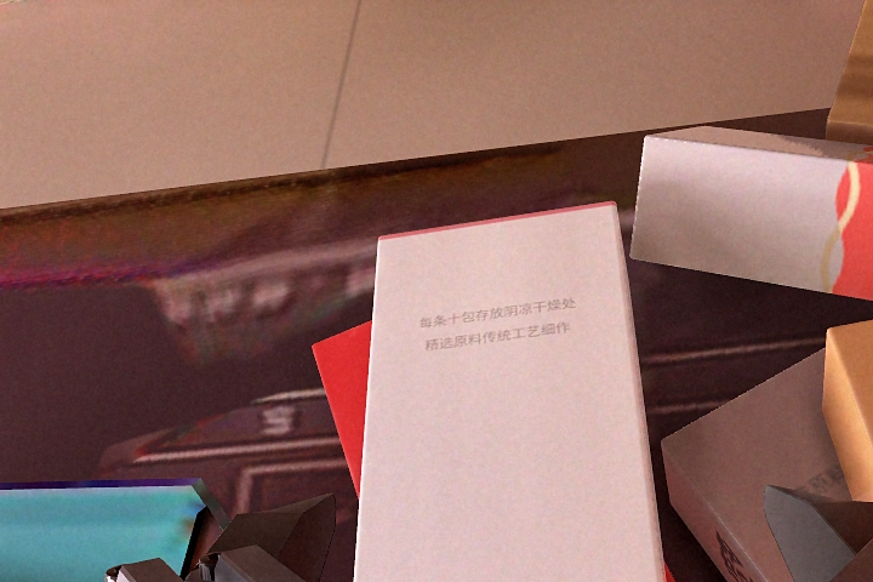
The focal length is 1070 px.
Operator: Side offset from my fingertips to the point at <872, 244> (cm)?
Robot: Right: 11.8 centimeters.
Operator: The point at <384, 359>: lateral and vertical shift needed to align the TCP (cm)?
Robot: Left: 5.1 centimeters and up: 0.5 centimeters.
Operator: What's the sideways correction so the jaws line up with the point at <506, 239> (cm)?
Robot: Left: 1.0 centimeters.
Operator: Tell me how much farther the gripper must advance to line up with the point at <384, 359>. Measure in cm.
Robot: 13.3 centimeters.
